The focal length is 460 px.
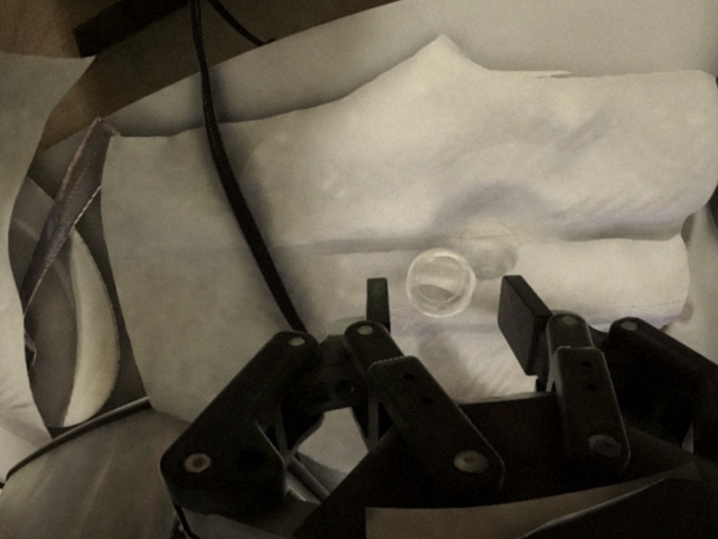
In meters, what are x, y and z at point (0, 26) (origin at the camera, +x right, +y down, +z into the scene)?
(-0.930, -0.596, 0.799)

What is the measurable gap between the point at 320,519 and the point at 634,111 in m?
0.172

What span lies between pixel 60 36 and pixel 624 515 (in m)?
1.215

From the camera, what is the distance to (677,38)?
176 mm

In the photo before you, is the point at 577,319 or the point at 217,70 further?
the point at 217,70

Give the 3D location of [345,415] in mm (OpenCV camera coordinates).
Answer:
(-7, 77, 234)

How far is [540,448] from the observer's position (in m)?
0.080

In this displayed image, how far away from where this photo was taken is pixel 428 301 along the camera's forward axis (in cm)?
20.2

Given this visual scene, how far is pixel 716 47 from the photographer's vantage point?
0.576 ft

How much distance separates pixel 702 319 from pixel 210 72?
31.4 cm

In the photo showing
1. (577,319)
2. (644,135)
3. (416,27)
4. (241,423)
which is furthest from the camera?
(416,27)

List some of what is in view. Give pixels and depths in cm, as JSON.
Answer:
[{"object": "black power cord", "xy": [242, 211], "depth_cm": 19.3}, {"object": "clear round lid", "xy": [441, 266], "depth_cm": 19.7}]

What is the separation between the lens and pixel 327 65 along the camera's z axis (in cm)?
18.7

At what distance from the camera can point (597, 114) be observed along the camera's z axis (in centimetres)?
15.0

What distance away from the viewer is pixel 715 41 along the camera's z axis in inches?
6.87

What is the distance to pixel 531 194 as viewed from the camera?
0.171 metres

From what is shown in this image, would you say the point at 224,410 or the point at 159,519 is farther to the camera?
the point at 159,519

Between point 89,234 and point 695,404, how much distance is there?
0.264 m
